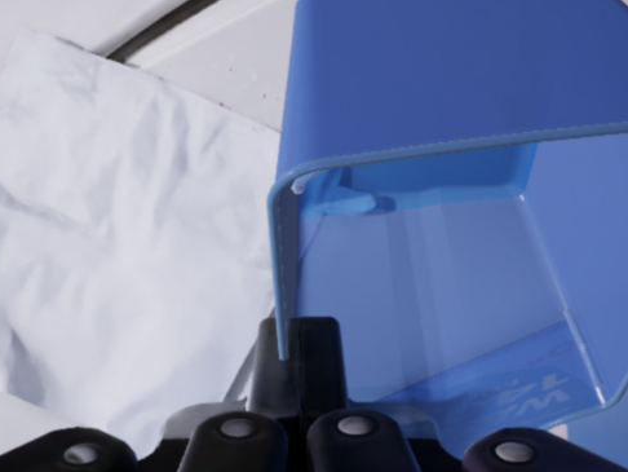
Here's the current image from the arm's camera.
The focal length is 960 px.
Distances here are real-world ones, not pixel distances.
direct distance pixel column 238, row 371–pixel column 71, row 53 = 19.7 cm
camera range to pixel column 189, row 80 = 50.6 cm
distance from camera to pixel column 211, row 395 = 51.3 cm
pixel column 211, row 395 distance from pixel column 328, row 339 = 37.5 cm
pixel column 67, row 245 / pixel column 189, row 80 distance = 11.3 cm
